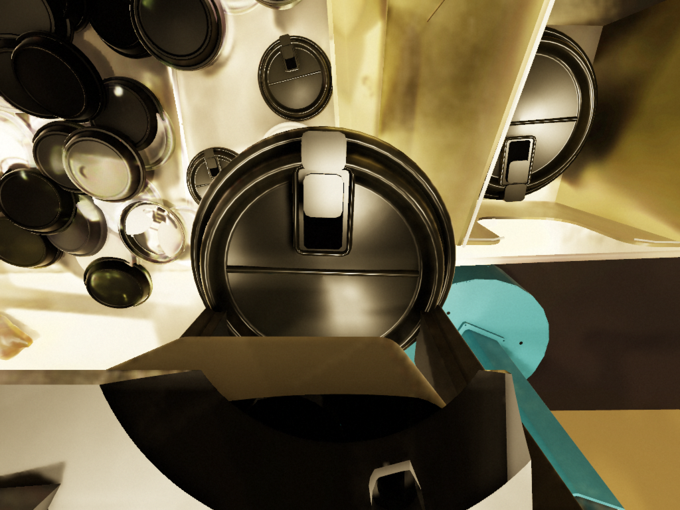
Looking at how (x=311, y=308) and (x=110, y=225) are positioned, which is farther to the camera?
(x=110, y=225)

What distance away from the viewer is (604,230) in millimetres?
152

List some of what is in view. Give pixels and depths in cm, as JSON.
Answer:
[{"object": "black flip tab lid", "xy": [366, 232], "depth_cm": 9.9}]

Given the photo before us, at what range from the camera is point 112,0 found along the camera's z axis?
336 millimetres

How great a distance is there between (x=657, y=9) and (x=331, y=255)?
19.7 centimetres

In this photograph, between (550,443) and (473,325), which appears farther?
(473,325)

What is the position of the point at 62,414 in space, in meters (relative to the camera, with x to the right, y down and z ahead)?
(-0.012, 0.007, 0.014)

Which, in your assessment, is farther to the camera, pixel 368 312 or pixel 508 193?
pixel 508 193

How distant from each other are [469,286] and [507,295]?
13.8 centimetres

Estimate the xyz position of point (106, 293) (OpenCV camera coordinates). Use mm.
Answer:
(-336, 56, 461)

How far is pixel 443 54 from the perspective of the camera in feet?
0.486

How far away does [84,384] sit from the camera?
0.54 inches

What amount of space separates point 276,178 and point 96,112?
1.344ft

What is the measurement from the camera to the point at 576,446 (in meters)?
0.758

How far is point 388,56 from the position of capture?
1.062ft

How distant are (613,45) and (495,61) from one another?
136 mm

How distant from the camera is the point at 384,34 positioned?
1.155ft

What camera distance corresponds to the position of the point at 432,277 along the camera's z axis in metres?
0.101
